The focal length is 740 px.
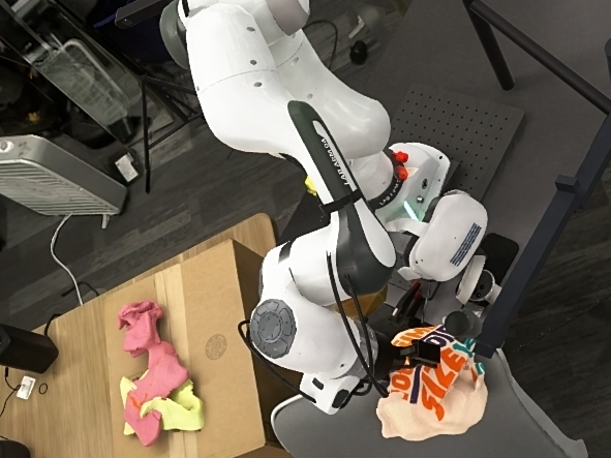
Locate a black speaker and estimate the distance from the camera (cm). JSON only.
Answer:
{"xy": [28, 354], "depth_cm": 202.2}

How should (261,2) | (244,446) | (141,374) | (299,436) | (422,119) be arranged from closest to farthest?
1. (261,2)
2. (299,436)
3. (244,446)
4. (141,374)
5. (422,119)

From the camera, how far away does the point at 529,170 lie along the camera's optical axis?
1540 mm

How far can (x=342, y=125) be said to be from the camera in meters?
1.267

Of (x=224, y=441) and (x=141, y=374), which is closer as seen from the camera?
(x=224, y=441)

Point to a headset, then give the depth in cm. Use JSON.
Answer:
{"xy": [466, 225], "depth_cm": 132.8}

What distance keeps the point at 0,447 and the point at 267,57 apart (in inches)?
56.39

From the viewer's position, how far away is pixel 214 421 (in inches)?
56.38

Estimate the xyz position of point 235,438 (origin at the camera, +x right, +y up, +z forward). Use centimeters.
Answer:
(-13.4, -39.9, 139.4)

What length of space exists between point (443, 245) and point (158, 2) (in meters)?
0.752

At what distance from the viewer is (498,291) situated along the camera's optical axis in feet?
4.571

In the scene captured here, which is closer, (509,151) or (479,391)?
(479,391)

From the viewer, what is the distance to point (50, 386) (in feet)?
6.762

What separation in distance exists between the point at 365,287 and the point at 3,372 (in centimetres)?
162.1

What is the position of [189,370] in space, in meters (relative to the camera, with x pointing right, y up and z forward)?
(-0.235, -0.289, 1.512)

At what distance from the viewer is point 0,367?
2.188m

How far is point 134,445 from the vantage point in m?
1.509

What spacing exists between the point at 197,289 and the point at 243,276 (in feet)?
0.336

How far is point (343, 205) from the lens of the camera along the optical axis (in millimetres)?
899

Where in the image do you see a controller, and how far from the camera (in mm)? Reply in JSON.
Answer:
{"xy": [479, 285], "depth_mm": 1408}
